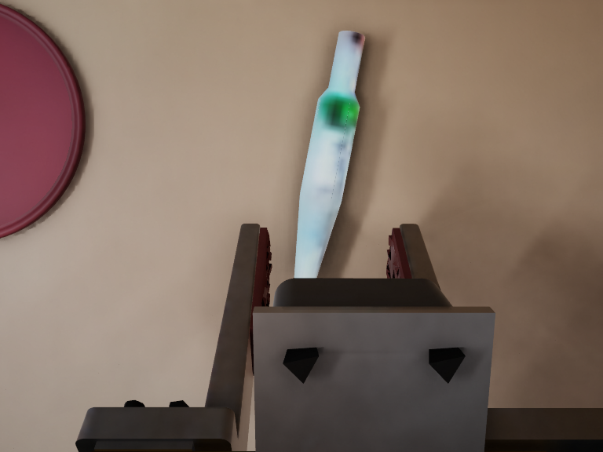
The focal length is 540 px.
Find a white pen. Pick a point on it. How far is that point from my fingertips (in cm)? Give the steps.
Where the fingertips would meet: pixel (328, 249), depth: about 15.9 cm
White pen: pixel (313, 193), depth: about 19.6 cm
Ahead = object depth - fingertip depth = 19.6 - 15.9 = 3.7 cm
Right of the fingertips: about -0.4 cm
Down from the fingertips: about -1.9 cm
Total distance = sqrt(ahead^2 + right^2 + down^2) = sqrt(3.7^2 + (-0.4)^2 + (-1.9)^2) = 4.2 cm
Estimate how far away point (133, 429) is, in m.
0.090
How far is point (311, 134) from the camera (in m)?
0.201
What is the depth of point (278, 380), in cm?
6.2
